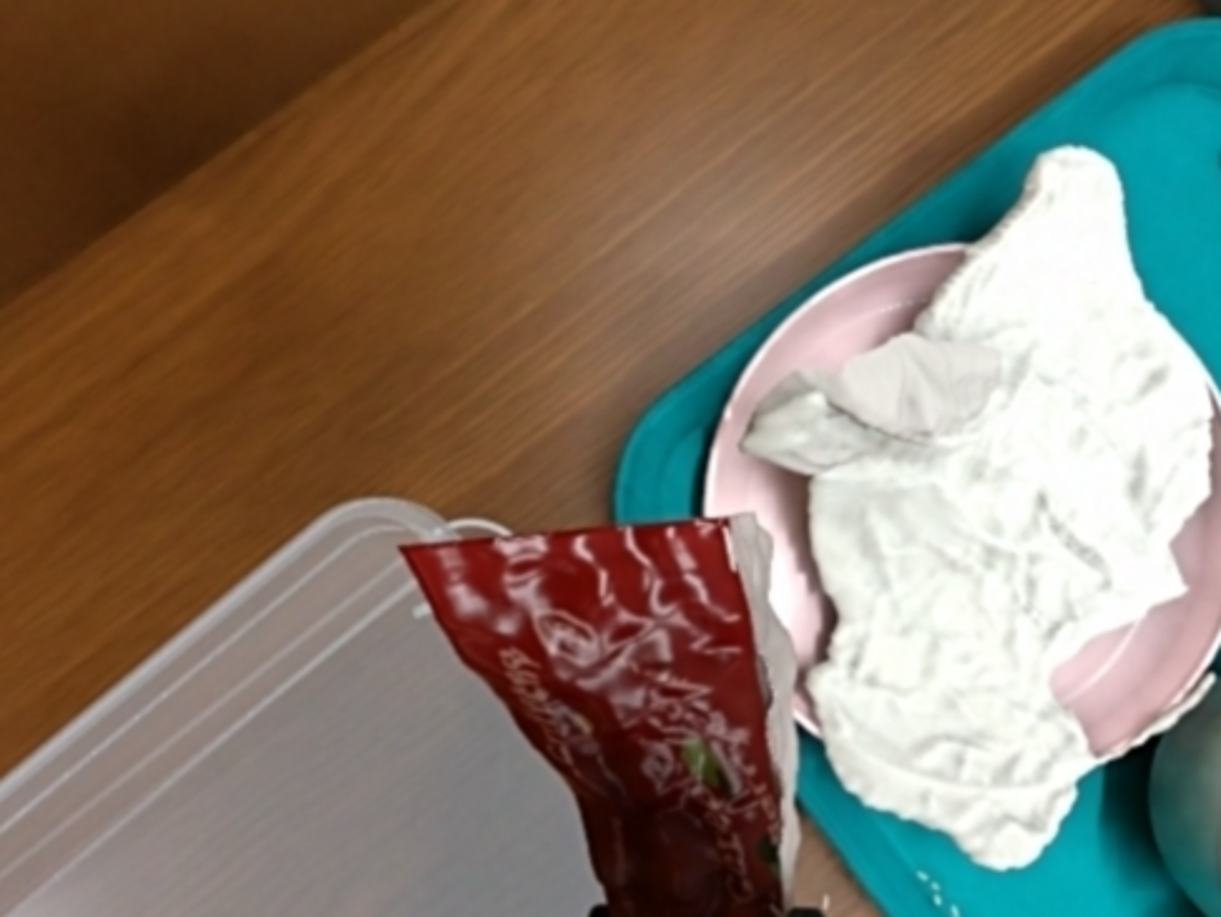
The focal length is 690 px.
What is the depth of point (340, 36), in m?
0.25
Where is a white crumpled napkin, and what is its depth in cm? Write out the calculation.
Position in the image: (1056, 383)
Edge pixels: (819, 569), (1208, 459)
Size in the image = √((1208 - 819)² + (569 - 459)²) = 404 px
True size ≈ 13.5 cm
Distance from the camera = focal length · true size / size in the image = 690 · 13.5 / 404 = 23.1 cm
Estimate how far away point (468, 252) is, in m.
0.27
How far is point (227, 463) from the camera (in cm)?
26.3
